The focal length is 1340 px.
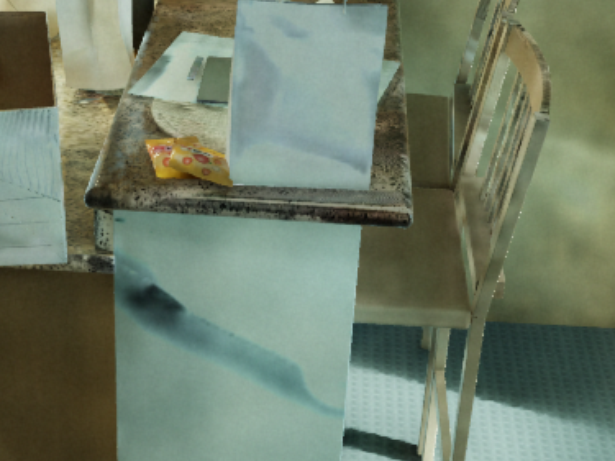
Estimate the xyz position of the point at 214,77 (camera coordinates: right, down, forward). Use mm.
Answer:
(-166, -270, 2378)

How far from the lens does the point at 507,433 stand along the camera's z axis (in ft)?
10.257

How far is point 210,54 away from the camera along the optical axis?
8.200 ft

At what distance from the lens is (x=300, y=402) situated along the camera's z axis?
2224 mm

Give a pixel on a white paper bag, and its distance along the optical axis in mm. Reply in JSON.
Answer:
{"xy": [279, 135], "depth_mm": 2024}

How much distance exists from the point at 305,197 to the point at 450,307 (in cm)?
40.3

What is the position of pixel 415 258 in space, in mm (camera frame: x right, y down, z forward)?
(198, 51, 2443)

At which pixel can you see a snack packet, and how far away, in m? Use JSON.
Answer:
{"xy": [207, 166], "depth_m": 2.067}

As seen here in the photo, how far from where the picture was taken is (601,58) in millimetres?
3177

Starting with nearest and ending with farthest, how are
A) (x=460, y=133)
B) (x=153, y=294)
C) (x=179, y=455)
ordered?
(x=153, y=294) < (x=179, y=455) < (x=460, y=133)

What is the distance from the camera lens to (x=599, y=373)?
336.4 cm

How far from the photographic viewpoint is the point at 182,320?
2148 mm

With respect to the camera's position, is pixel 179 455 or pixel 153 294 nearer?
pixel 153 294

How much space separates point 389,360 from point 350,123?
143.8 centimetres

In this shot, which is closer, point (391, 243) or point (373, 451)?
point (391, 243)

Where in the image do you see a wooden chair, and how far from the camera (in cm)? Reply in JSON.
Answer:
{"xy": [400, 281], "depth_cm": 237.0}

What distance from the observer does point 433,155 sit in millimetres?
2825

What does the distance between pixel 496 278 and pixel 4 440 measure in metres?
0.880

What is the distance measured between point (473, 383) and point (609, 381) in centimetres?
108.0

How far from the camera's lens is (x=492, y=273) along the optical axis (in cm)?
225.3
